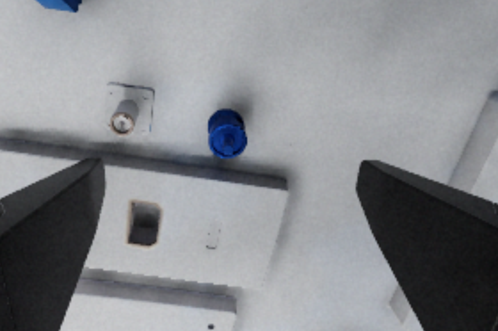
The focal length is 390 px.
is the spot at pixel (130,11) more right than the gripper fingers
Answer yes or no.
No.
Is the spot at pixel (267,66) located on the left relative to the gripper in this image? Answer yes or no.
No.
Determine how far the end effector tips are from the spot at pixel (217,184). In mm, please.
36
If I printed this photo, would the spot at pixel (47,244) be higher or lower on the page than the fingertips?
Lower.
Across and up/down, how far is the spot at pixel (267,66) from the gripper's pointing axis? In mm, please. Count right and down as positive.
[15, -24]
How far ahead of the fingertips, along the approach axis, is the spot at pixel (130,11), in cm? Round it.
4
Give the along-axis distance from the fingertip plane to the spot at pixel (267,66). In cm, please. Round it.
4
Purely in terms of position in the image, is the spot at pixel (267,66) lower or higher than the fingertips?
Higher.
